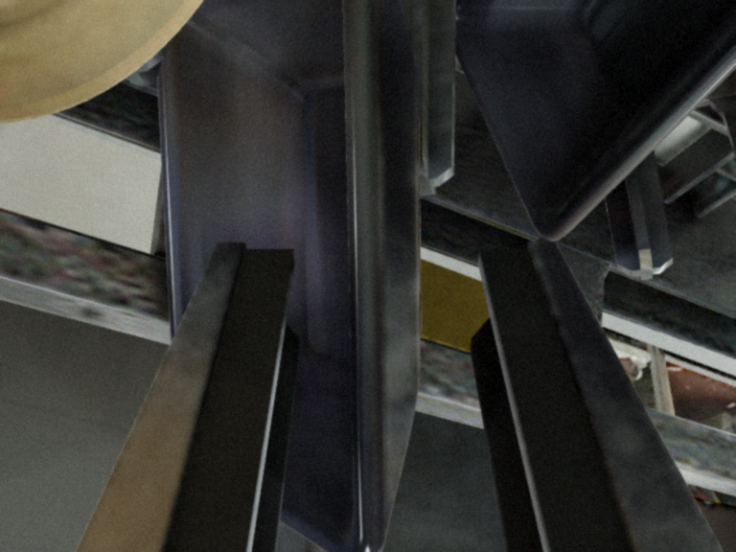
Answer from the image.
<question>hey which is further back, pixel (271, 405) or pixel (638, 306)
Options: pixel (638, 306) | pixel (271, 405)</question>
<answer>pixel (638, 306)</answer>
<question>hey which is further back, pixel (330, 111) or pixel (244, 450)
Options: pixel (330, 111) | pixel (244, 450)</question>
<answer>pixel (330, 111)</answer>
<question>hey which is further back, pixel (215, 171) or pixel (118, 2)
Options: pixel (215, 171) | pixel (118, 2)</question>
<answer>pixel (215, 171)</answer>
